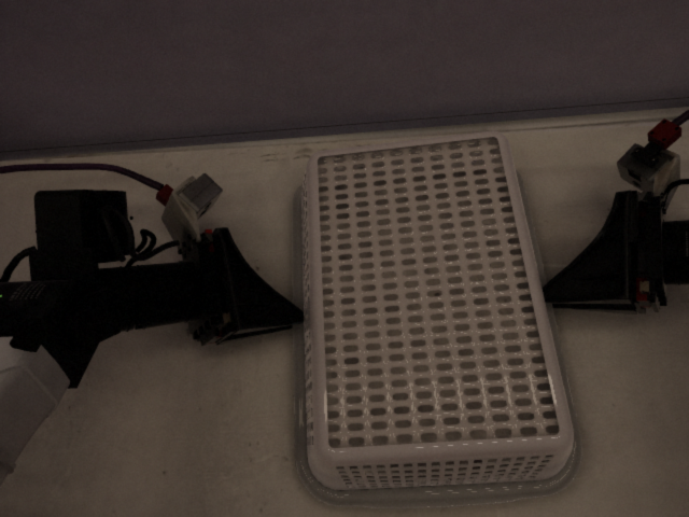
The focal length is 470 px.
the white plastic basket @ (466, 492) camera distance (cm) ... 42.2
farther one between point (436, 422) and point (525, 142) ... point (525, 142)
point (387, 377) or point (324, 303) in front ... point (387, 377)
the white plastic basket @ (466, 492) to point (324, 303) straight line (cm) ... 22.8
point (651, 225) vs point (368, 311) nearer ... point (651, 225)
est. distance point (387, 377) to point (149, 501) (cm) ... 27.5
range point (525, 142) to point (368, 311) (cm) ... 28.6
